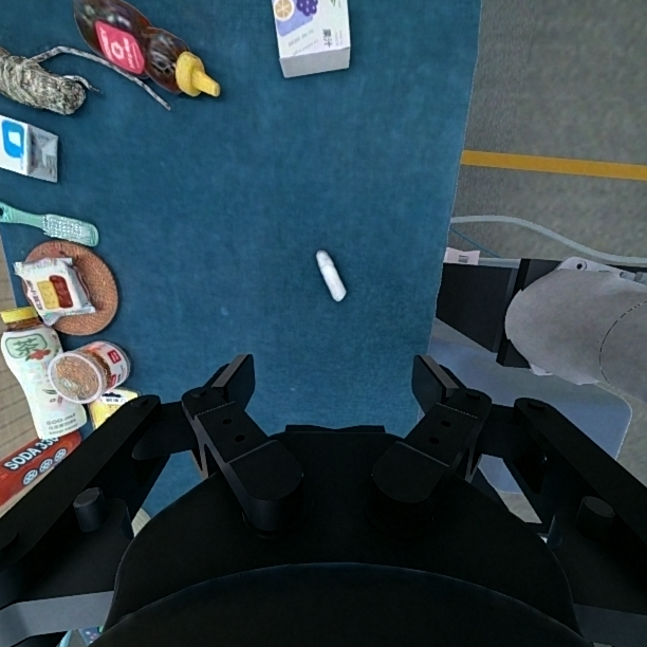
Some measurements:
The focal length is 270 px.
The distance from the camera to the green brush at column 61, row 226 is 16.1 in.
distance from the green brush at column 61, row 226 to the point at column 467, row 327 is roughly 28.0 in
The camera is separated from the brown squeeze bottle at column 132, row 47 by 13.0 in.
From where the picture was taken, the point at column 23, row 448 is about 17.8 in away.
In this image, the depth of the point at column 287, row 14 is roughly 12.6 in.
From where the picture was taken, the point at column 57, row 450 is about 18.9 in away.
